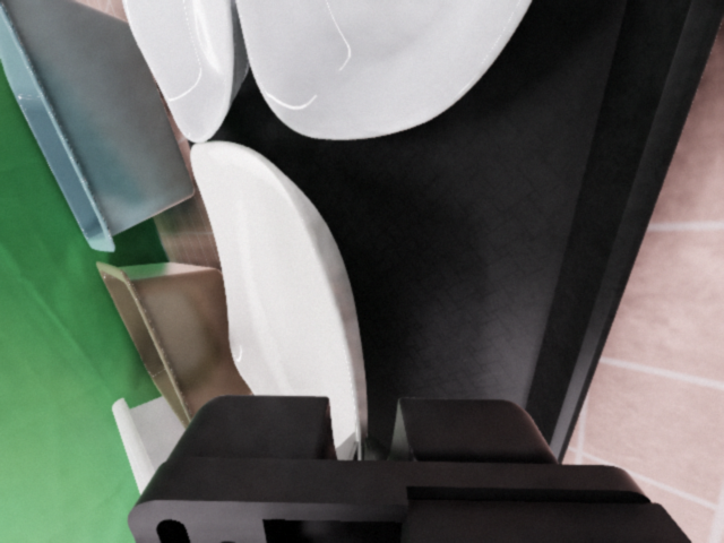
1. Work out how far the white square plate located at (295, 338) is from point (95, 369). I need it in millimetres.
507 mm
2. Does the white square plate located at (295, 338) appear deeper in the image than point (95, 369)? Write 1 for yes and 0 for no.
0
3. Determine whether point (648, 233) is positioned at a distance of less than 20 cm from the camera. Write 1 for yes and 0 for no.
1
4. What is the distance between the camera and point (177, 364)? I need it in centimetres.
31.6 cm
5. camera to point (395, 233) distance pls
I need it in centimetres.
15.2 cm
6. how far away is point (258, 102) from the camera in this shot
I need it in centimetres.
19.1 cm
